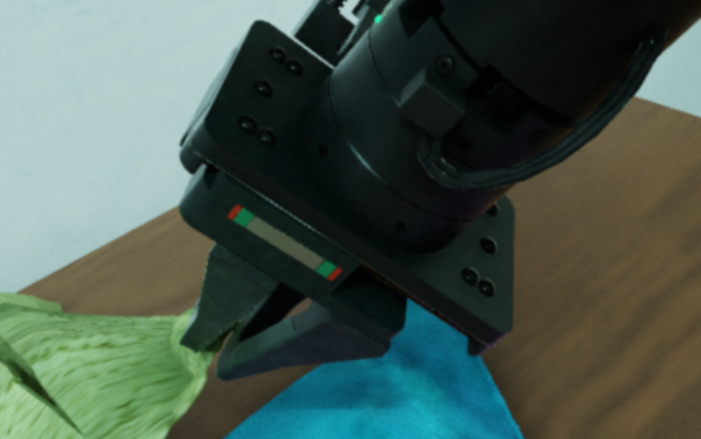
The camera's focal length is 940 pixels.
the depth at the surface at <512, 340>? Answer in a sentence. Answer: Measured from the camera, the surface at <512, 340> is 479 mm away.
What depth would a depth sensor at the camera report for the surface at <190, 329>? Answer in a sentence. Answer: The surface at <190, 329> sits 292 mm from the camera.
distance camera the surface at <559, 356>
Answer in a sentence. Answer: Looking through the camera, the surface at <559, 356> is about 465 mm away.
Which one is less deep in the scene, the surface at <514, 414> or the surface at <531, 284>? Answer in a sentence. Answer: The nearer to the camera, of the surface at <514, 414> and the surface at <531, 284>, is the surface at <514, 414>.
What distance is the surface at <319, 416> from the camera at? Answer in a sentence. Answer: The image puts the surface at <319, 416> at a depth of 445 mm.
From this vantage point, how far off is the surface at <261, 85>? Answer in a sentence. Answer: The surface at <261, 85> lies at roughly 255 mm from the camera.
Based on this photo, what's the distance between the surface at <319, 416> and the surface at <514, 414>? Reply in plain English. Answer: Straight-line distance, the surface at <319, 416> to the surface at <514, 414>: 92 mm.
